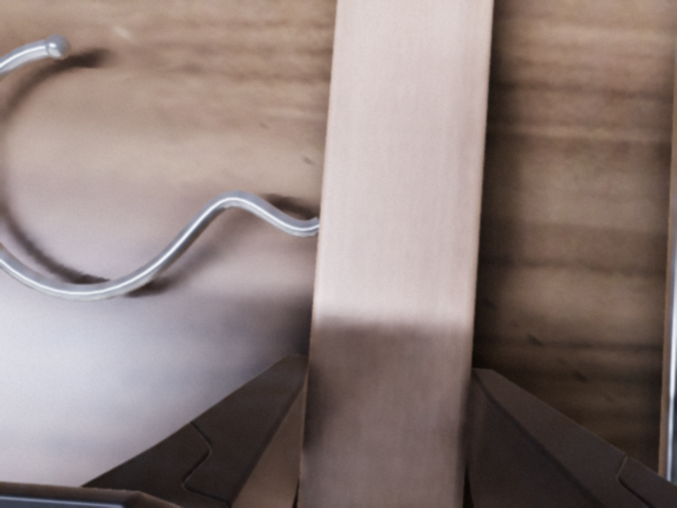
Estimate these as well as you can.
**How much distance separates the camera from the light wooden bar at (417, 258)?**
107 mm

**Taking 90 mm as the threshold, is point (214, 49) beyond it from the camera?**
yes

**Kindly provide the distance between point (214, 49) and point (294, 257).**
46 mm

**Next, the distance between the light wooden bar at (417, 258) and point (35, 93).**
86 mm

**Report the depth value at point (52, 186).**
128 mm

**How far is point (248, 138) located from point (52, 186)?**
41 mm

